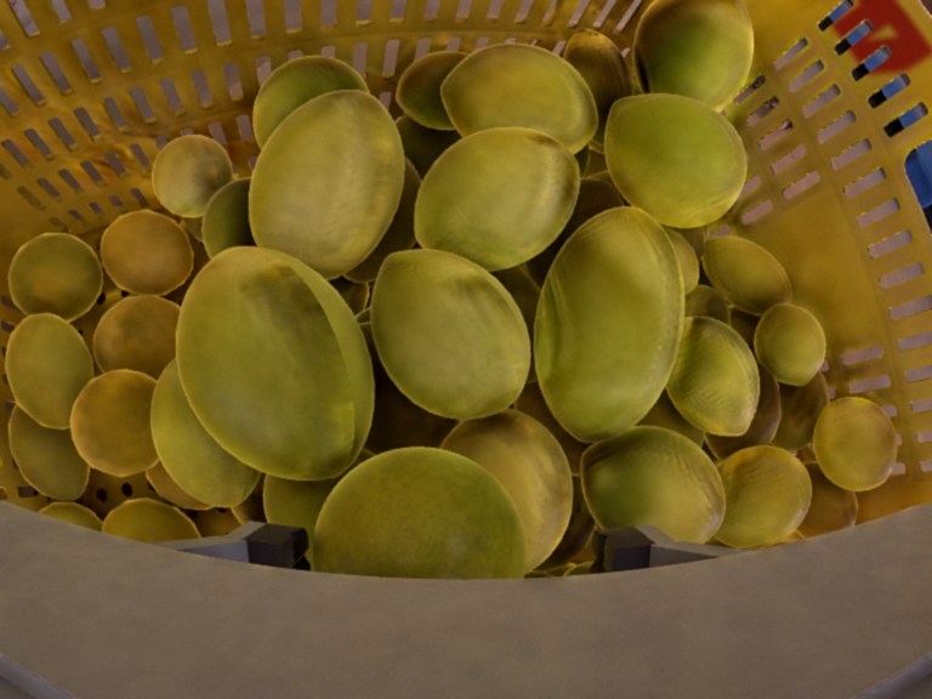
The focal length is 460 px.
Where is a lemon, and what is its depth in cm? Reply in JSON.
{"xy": [441, 306], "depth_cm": 12.6}
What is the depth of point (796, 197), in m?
0.205
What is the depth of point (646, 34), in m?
0.171
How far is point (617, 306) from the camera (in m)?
0.134
